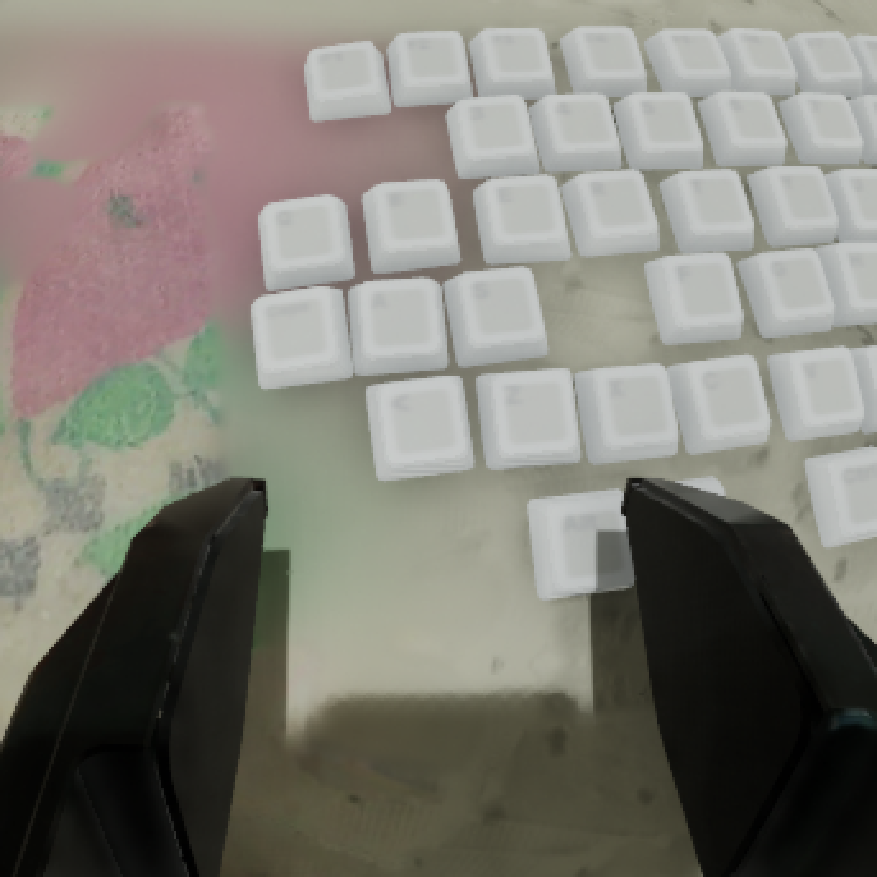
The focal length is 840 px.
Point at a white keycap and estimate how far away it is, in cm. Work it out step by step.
Position in the image: (318, 323)
Opposite edges: (253, 343), (347, 330)
Size in the image = sqrt((347 - 253)**2 + (343 - 330)**2) = 95 px
True size ~ 1.6 cm
Distance = focal length * true size / size in the image = 840 * 1.6 / 95 = 14.1 cm
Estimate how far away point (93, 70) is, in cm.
16.3
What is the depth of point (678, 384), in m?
0.136
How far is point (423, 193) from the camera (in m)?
0.143
